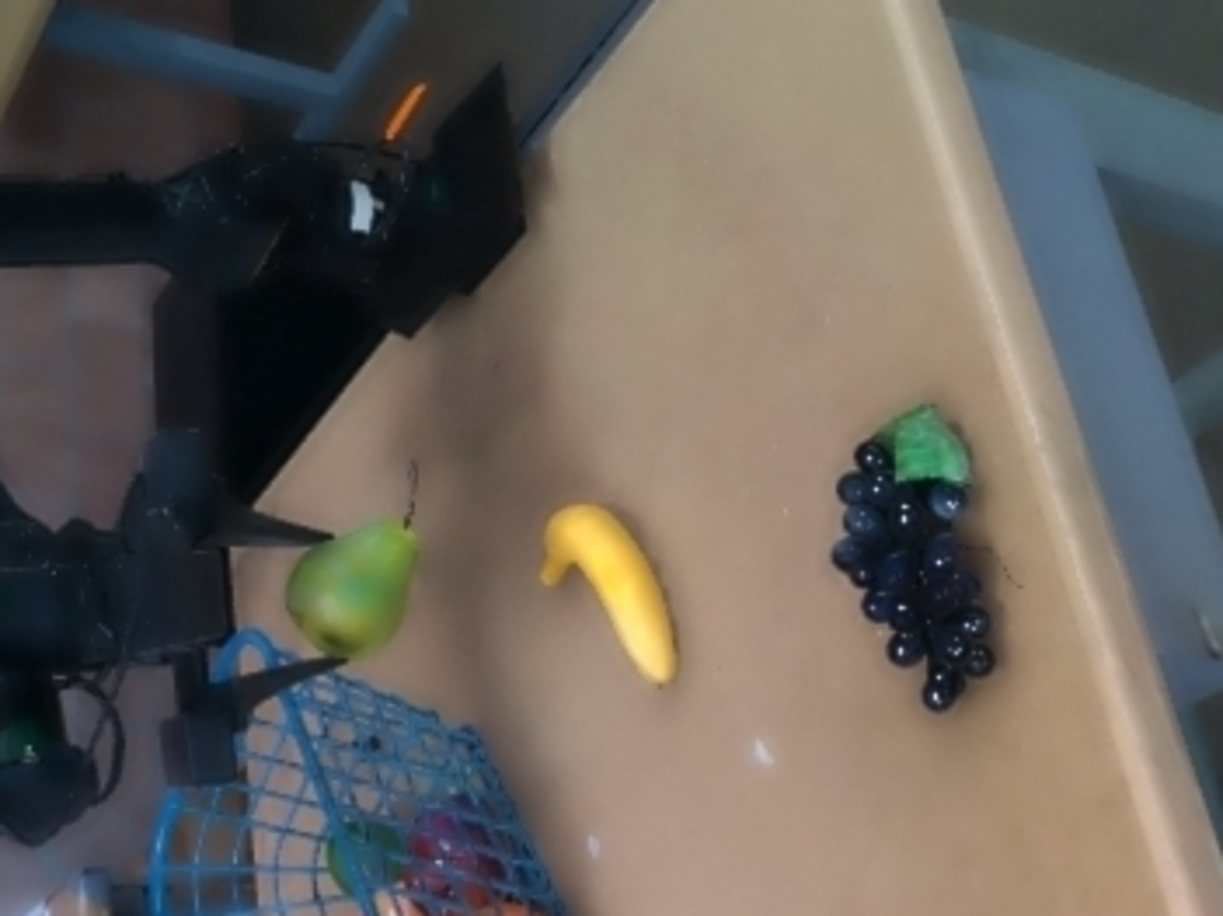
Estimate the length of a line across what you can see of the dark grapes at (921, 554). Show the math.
Actual span ≈ 12.6 cm
Edge pixels: (864, 439), (983, 678)
Span in the image = √((983 − 864)² + (678 − 439)²) = 267 px
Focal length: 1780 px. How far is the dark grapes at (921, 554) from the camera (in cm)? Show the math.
Distance from the camera = focal length × actual span ÷ span in the image = 1780 × 12.6 ÷ 267 = 84.0 cm
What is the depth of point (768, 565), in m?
0.97
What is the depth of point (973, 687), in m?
0.83
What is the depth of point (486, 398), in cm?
127.1
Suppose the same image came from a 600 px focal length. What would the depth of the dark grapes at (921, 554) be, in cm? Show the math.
Distance from the camera = focal length × actual span ÷ span in the image = 600 × 12.6 ÷ 267 = 28.3 cm
